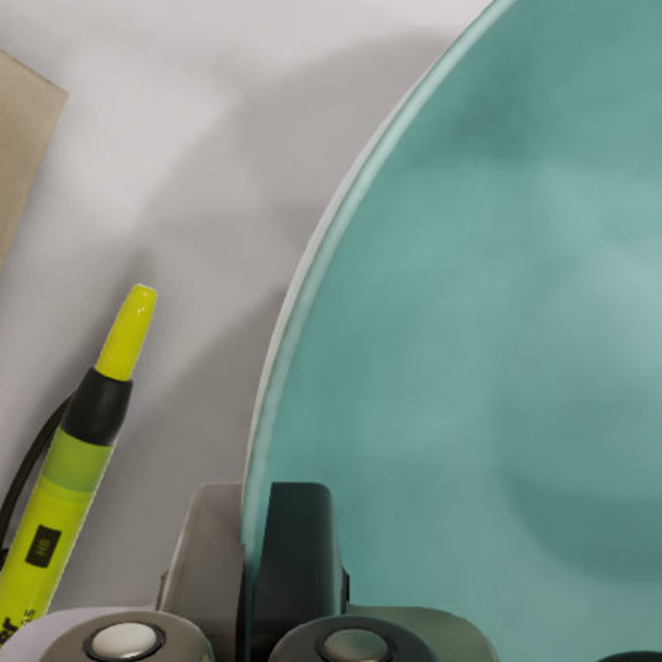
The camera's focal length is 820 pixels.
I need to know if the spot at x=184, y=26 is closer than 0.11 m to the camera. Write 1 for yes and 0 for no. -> 0
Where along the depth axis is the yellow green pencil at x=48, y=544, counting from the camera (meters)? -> The yellow green pencil at x=48, y=544 lies at roughly 0.177 m from the camera.
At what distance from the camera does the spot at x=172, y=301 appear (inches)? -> From where the picture was taken, the spot at x=172, y=301 is about 7.3 in away.
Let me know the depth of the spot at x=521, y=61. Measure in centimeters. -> From the lens, the spot at x=521, y=61 is about 12.2 cm away.
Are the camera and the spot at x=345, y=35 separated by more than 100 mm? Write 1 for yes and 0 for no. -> 1
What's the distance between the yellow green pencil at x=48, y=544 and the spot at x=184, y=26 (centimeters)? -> distance from the yellow green pencil at x=48, y=544 to the spot at x=184, y=26 is roughly 11.5 cm
